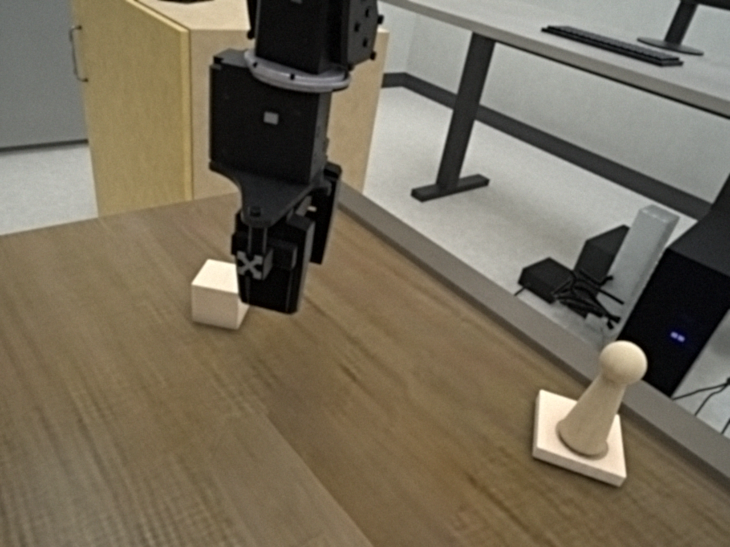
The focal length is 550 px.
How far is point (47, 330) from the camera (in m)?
0.304
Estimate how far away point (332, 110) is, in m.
1.169
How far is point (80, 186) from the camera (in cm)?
190.7
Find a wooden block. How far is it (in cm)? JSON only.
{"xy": [218, 288], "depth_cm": 31.4}
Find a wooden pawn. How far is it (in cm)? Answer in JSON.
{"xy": [625, 370], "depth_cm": 24.8}
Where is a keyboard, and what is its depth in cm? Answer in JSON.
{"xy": [606, 46], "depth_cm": 141.8}
